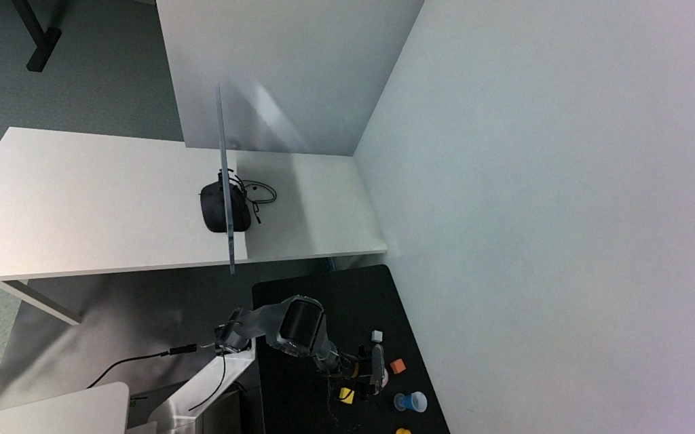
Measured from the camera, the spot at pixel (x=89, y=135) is 1040 mm away.
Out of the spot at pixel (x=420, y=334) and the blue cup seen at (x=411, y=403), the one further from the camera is the spot at pixel (x=420, y=334).
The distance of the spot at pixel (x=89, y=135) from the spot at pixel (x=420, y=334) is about 1525 mm.
